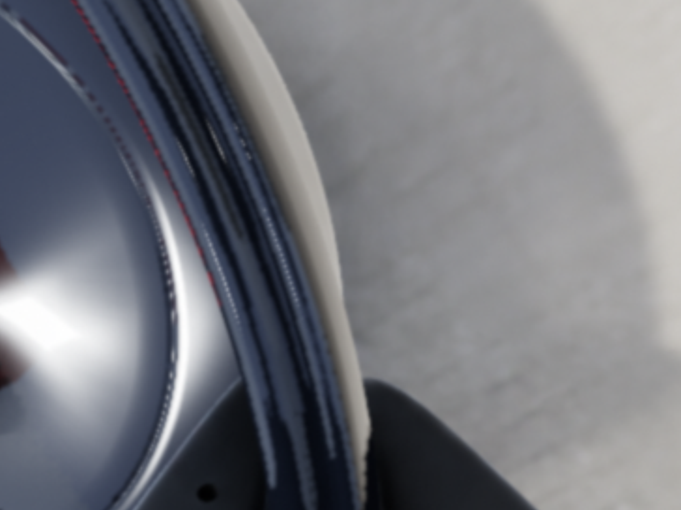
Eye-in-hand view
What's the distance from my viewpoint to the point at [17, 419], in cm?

I'd estimate 10.2 centimeters.

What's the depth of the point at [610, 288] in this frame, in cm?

It's about 10.9 centimeters away.

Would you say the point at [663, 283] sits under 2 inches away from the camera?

No.

